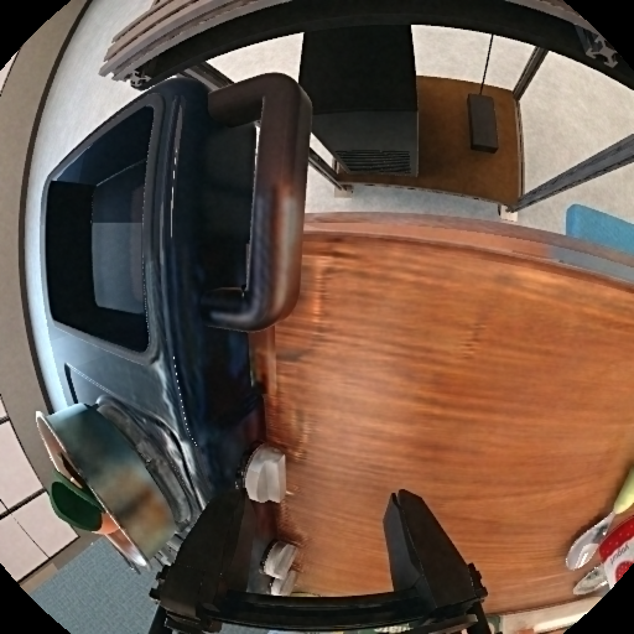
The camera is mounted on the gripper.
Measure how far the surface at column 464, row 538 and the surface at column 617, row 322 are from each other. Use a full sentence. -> Taking depth into account, the surface at column 464, row 538 and the surface at column 617, row 322 are 135 mm apart.
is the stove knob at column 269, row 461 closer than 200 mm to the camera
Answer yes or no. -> Yes.
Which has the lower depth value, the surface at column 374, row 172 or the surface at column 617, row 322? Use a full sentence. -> In this photo, of the surface at column 374, row 172 and the surface at column 617, row 322, the one closer to the camera is the surface at column 617, row 322.
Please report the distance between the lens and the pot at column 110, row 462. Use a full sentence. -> The camera sees the pot at column 110, row 462 at a depth of 78 mm.
